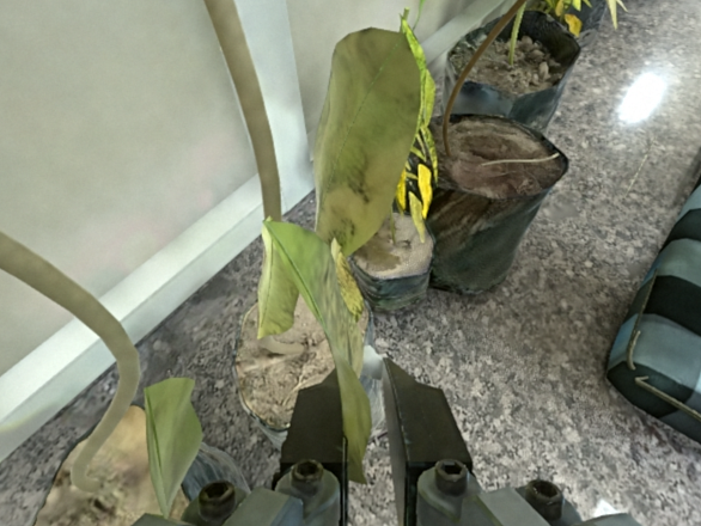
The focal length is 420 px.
Where along the depth axis is the small plant bag at (x=400, y=254), counting from the camera?
35.3 centimetres.
What's farther from the viewpoint: pixel (x=128, y=415) or pixel (x=80, y=353)?
Pixel (x=80, y=353).
What depth does the camera see pixel (x=451, y=163) at?
37.3 centimetres.
In this image, is pixel (x=674, y=311) over 80 centimetres away from the camera?
No.
